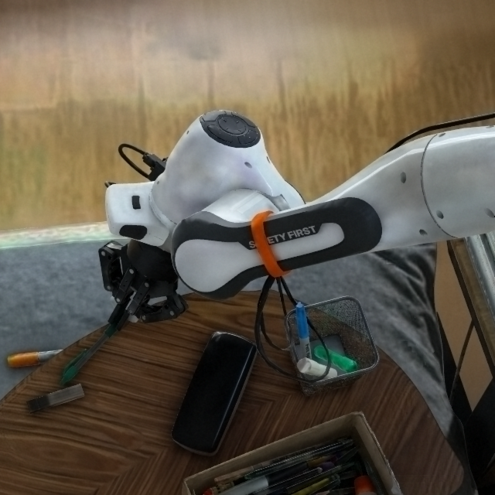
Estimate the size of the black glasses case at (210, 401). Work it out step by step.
Physical span: about 16.2 cm
Endpoints: (191, 451), (237, 334)
Span in pixels = sqrt((237 - 191)^2 + (451 - 334)^2) = 126 px
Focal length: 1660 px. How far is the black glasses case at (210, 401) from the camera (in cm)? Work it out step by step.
Depth = focal length * physical span / span in pixels = 1660 * 16.2 / 126 = 213.4 cm
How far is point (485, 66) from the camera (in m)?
3.302
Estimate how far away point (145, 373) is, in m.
2.106
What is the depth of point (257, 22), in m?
3.353
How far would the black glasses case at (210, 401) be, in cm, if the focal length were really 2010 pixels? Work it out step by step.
Depth = focal length * physical span / span in pixels = 2010 * 16.2 / 126 = 258.4 cm
